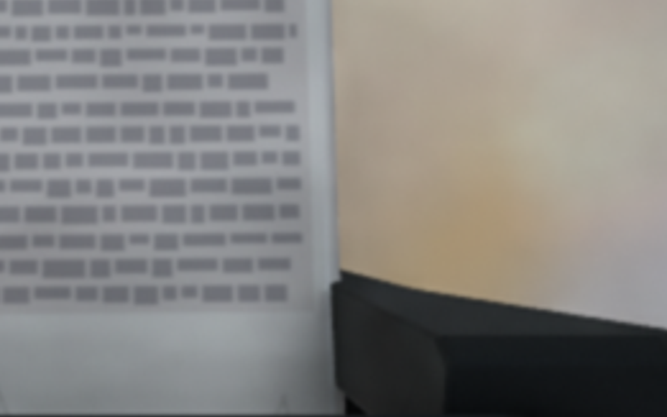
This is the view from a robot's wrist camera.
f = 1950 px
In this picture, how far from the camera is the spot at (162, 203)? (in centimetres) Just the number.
18.4
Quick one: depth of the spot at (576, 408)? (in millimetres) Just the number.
134
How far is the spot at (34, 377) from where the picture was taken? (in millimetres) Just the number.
179
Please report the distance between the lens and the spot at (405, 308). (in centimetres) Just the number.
15.7
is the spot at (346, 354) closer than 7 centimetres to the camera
Nope
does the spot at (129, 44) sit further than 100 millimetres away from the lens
Yep
